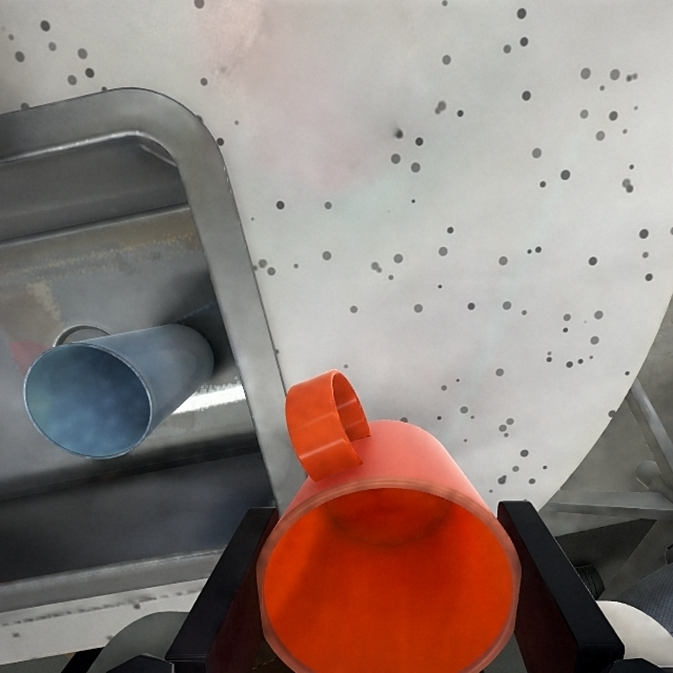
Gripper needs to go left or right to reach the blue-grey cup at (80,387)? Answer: Left.
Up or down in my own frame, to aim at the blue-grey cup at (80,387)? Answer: Up.
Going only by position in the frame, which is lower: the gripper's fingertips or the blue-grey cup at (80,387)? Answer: The gripper's fingertips.
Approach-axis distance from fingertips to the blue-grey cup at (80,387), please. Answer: 7.0 centimetres.
